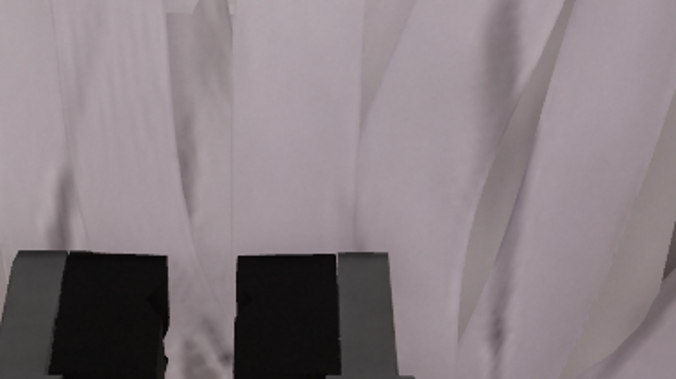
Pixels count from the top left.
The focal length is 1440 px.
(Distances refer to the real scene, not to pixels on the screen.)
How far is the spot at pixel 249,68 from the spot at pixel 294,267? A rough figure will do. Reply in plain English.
Around 2 cm.
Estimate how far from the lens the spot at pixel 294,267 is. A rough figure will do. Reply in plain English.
Roughly 13 cm.
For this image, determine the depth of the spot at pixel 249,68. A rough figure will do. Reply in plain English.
I'd say 13 cm.
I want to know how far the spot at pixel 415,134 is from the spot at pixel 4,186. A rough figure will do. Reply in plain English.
It comes to 4 cm.
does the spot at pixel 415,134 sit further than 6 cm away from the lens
Yes.
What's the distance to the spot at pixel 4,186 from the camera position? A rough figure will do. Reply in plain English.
About 13 cm.
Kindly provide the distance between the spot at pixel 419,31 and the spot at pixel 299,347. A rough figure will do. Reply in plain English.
Just about 3 cm.
